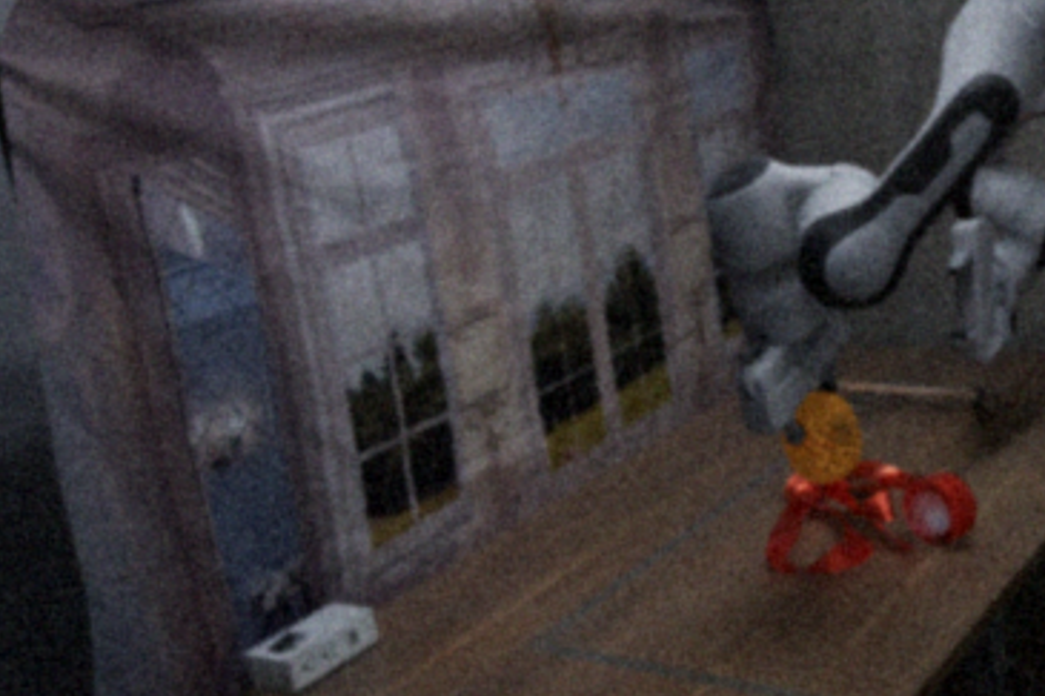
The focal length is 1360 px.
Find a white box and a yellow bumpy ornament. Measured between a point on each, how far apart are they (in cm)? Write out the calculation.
White box: pixel (279, 665), depth ≈ 154.0 cm
Yellow bumpy ornament: pixel (814, 456), depth ≈ 147.7 cm
Offset across the image ≈ 64.8 cm
Depth offset = 154.0 − 147.7 = 6.3 cm
Straight-line distance = √(offset across the image² + depth offset²) = √(64.8² + 6.3²) = 65.1 cm
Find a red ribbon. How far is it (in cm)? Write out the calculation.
Location: (946, 508)
Edges: (770, 534), (970, 489)
Span in the image = √((970 − 770)² + (534 − 489)²) = 205 px
True span ≈ 28.2 cm
Distance = focal length × true span ÷ span in the image = 1360 × 28.2 ÷ 205 = 187.1 cm
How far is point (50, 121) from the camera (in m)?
1.279
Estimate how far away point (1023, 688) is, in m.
2.758
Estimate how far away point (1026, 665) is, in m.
2.737
